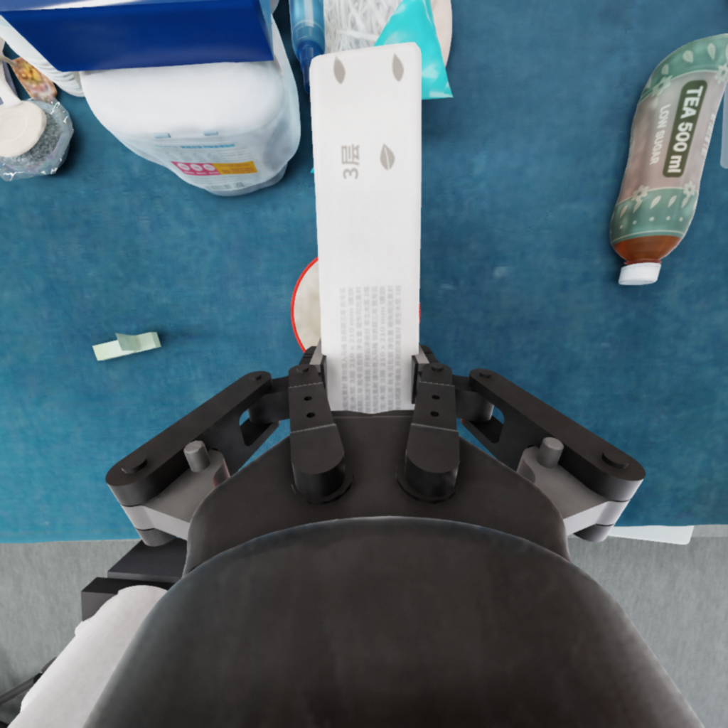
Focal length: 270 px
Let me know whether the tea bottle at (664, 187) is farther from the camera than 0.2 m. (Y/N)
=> Y.
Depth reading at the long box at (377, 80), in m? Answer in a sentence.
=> The long box at (377, 80) lies at roughly 0.114 m from the camera.
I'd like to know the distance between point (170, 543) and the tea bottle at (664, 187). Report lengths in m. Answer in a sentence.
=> In the real scene, point (170, 543) and the tea bottle at (664, 187) are separated by 0.796 m, point to point.
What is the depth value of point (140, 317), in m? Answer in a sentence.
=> In camera coordinates, point (140, 317) has a depth of 0.341 m.
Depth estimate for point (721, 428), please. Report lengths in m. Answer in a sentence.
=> The distance from the camera to point (721, 428) is 0.354 m.
